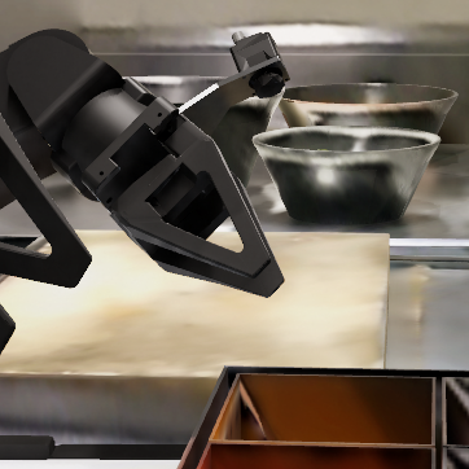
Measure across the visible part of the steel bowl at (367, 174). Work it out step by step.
True size ~ 15.7 cm
Edge pixels: (271, 175), (422, 175)
Apparent size = 422 - 271 = 151 px
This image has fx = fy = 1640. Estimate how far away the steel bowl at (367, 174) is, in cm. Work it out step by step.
Distance = focal length * true size / apparent size = 1640 * 15.7 / 151 = 170.5 cm
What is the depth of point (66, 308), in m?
1.166
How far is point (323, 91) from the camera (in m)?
2.192
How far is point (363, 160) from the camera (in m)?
1.650
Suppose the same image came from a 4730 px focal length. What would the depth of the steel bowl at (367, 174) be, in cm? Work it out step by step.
Distance = focal length * true size / apparent size = 4730 * 15.7 / 151 = 491.8 cm
